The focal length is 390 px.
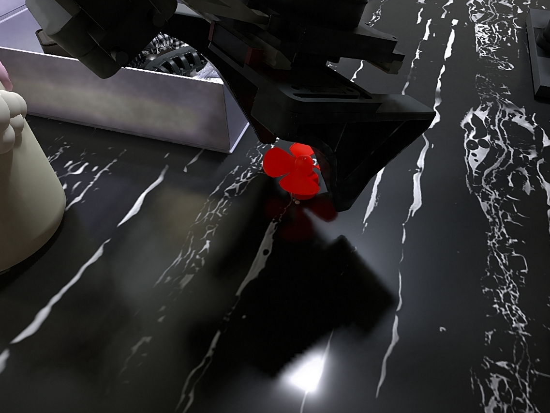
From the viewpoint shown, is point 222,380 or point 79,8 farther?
point 222,380

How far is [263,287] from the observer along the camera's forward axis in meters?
0.227

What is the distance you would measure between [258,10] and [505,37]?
1.447 feet

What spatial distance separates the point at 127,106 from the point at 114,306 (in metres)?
0.166

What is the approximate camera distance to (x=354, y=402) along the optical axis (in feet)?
0.599

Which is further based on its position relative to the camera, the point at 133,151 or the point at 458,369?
the point at 133,151

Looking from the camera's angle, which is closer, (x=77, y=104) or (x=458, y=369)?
(x=458, y=369)

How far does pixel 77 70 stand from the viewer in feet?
0.995

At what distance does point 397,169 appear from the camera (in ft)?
0.982

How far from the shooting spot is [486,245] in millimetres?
247

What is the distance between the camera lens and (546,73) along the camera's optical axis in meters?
0.375

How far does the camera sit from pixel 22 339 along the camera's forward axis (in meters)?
0.207

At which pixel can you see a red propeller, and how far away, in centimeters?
[275, 161], 27.1 centimeters

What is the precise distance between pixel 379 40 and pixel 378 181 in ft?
0.425

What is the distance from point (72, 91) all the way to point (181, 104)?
0.097 m

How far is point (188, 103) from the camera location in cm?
29.3

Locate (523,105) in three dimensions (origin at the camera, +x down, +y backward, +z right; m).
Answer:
(-0.095, -0.362, 0.235)

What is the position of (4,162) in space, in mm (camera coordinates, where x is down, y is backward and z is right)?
(-22, -205, -139)
